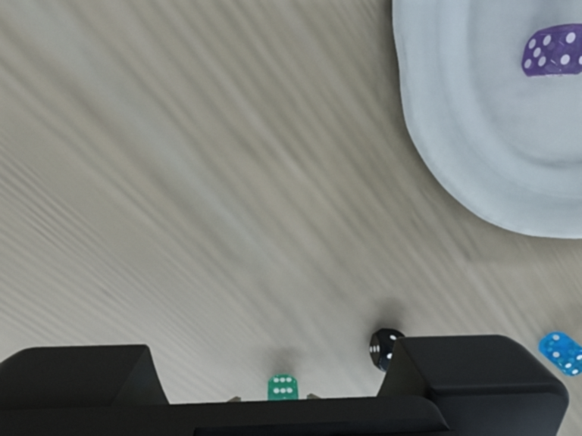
<question>Work out which of the surface at (67,150) and the blue die at pixel (567,364) is closer to the camera.</question>
<answer>the surface at (67,150)</answer>
<question>Quick one: depth of the purple die at pixel (546,57) (cm)?</question>
<answer>about 9.9 cm</answer>
<question>camera distance: the surface at (151,163) less than the surface at (498,328)?</question>
<answer>yep</answer>
<question>The surface at (274,113) or the surface at (188,280): which one is farther away from the camera?</question>
<answer>the surface at (188,280)</answer>
<question>For my depth test, please say which of the surface at (470,63) and the surface at (403,256) is the farther object.</question>
<answer>the surface at (403,256)</answer>
<question>What is the Euclidean distance between the purple die at pixel (546,57) and the blue die at pixel (567,364) (cm)?</question>
<answer>about 13.3 cm</answer>
